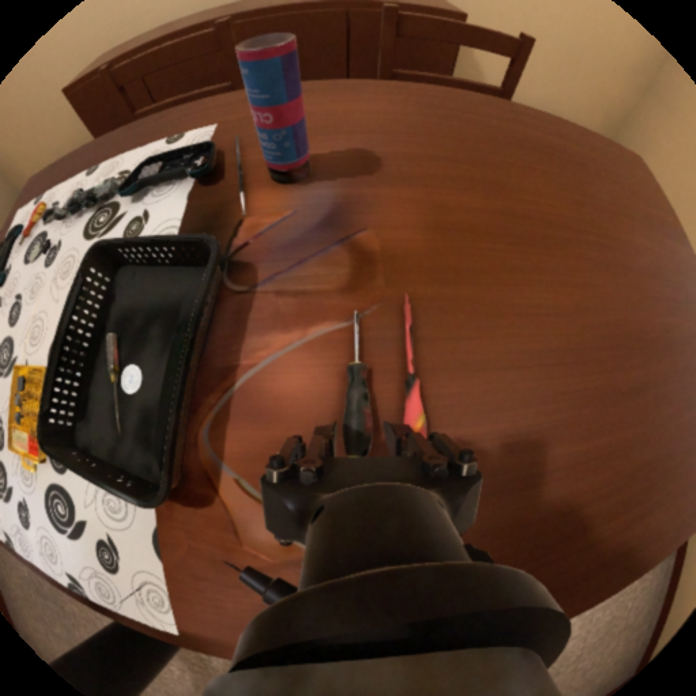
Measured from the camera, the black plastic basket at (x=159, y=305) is 28 centimeters away.
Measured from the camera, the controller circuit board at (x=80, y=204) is 32 centimeters away.
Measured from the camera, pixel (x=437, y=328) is 27 centimeters away.
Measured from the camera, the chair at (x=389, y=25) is 40 centimeters away.
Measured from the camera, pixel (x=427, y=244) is 30 centimeters away.
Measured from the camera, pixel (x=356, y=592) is 3 centimeters away.
